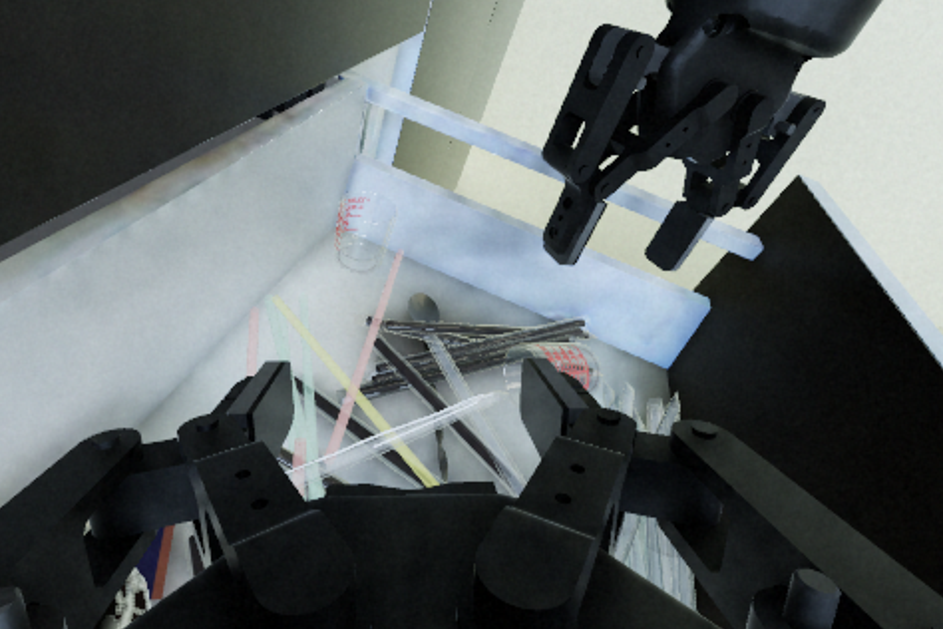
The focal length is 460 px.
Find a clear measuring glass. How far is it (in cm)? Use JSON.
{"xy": [363, 237], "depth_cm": 34.3}
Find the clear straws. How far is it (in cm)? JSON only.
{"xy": [333, 466], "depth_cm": 21.4}
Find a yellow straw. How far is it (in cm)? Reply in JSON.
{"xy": [319, 349], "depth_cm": 28.6}
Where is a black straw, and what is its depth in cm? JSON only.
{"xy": [460, 357], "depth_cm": 31.6}
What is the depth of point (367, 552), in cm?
6.9
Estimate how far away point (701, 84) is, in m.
0.198
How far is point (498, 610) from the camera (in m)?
0.052
